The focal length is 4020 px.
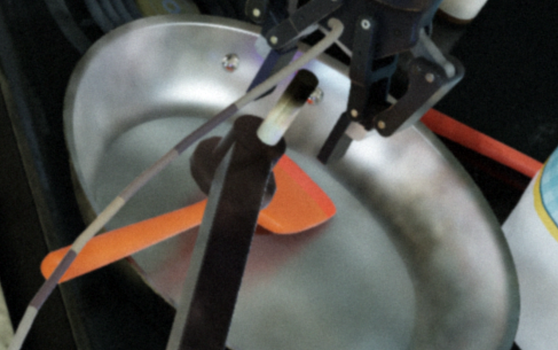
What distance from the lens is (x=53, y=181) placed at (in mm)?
2413

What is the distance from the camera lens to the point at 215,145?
2.038 m

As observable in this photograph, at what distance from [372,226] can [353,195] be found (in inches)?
1.02

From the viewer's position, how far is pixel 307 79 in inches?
78.63

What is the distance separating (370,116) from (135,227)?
0.498ft

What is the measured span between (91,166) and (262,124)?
428 mm

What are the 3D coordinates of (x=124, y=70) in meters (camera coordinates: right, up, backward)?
(-0.095, 0.064, -2.478)

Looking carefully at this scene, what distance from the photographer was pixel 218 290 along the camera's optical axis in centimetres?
192.2

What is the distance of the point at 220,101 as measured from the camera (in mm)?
2536

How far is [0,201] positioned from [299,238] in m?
0.186

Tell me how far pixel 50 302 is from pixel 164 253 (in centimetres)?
7.6

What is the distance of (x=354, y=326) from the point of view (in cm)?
245.5

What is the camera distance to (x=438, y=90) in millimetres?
2302

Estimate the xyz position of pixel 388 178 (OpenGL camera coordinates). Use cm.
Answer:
(7.0, -0.2, -255.4)

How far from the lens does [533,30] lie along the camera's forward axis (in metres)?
2.813

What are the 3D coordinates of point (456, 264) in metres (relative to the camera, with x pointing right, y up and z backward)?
(0.111, -0.056, -2.520)

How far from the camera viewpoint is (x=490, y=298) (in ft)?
8.161

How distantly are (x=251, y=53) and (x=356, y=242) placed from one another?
13.8 cm
